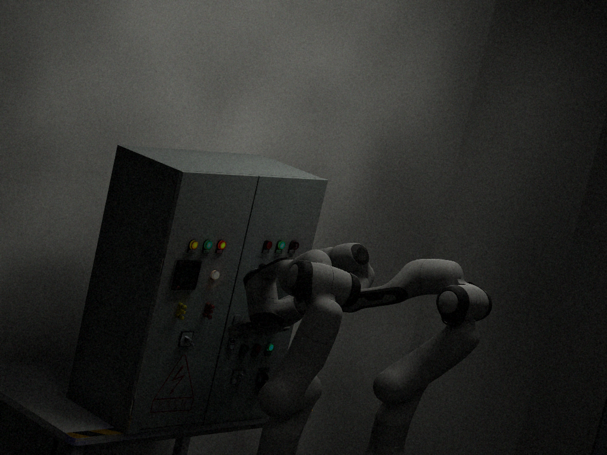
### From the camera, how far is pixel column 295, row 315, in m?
4.49 meters

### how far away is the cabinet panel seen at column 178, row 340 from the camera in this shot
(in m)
4.54 meters

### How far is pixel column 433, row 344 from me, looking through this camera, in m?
4.43 meters

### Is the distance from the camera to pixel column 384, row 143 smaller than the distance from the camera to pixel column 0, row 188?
no

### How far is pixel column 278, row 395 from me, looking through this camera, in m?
4.05 meters

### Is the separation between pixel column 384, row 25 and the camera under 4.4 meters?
no

